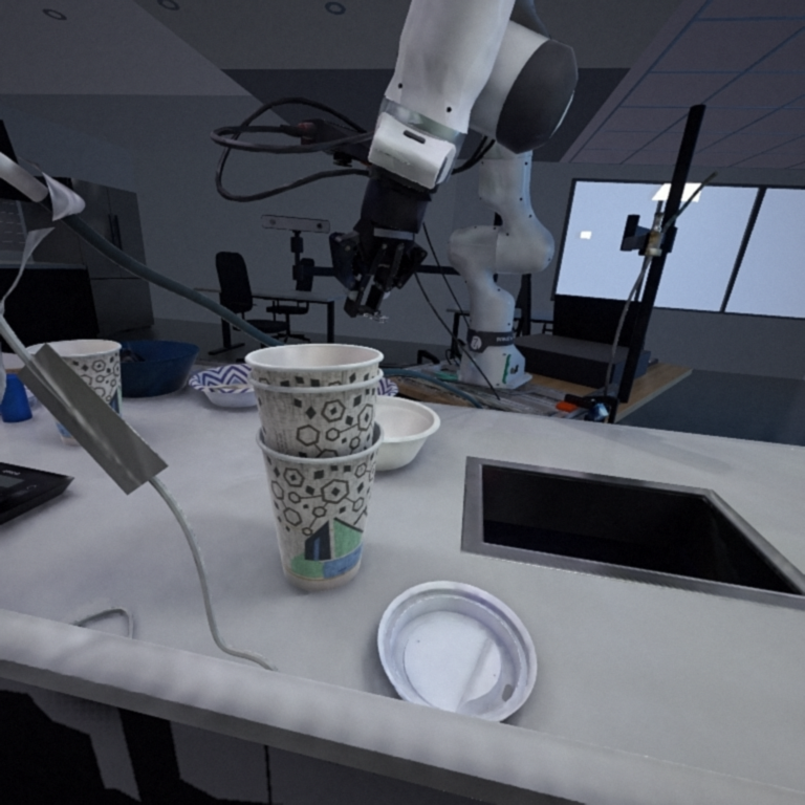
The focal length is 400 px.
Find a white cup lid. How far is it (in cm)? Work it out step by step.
Position in the image: (432, 654)
Edge pixels: (378, 629), (536, 665)
Span in the image = √((536 − 378)² + (665 − 629)²) = 162 px
Real span ≈ 9.4 cm
Depth = focal length × real span / span in the image = 400 × 9.4 / 162 = 23.2 cm
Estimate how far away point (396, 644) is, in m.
0.252
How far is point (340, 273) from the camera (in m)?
0.457
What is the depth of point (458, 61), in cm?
33.4
